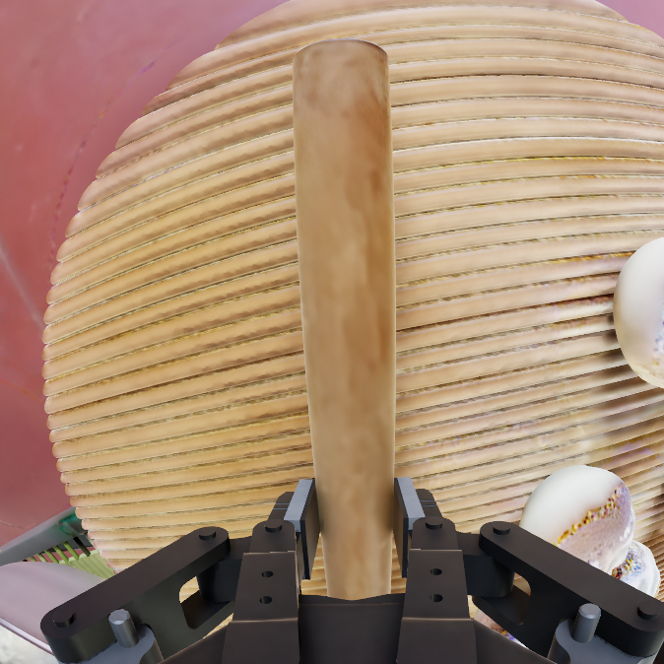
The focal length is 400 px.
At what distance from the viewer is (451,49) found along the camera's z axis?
0.122 m

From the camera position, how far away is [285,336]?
15.4cm

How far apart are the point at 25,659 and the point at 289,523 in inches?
19.44

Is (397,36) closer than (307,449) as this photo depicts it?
Yes

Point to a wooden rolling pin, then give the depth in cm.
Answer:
(325, 180), 10.0 cm

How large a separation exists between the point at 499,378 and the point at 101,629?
15.8 centimetres

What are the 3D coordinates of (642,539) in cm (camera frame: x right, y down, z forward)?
(20.1, 12.5, 17.8)

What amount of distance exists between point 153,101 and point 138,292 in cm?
7.8

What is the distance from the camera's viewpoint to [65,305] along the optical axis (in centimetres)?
15.4

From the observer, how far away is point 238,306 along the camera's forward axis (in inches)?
5.95

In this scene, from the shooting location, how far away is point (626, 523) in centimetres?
13.1

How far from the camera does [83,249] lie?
0.151m

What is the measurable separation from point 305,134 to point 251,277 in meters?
0.063

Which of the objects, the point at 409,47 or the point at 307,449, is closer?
the point at 409,47

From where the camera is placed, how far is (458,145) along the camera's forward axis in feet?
0.433

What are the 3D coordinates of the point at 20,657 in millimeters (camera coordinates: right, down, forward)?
(-377, 349, 252)

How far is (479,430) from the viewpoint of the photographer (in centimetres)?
16.0

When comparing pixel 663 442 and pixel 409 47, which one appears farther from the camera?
pixel 663 442

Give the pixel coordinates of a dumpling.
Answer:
(663,283)
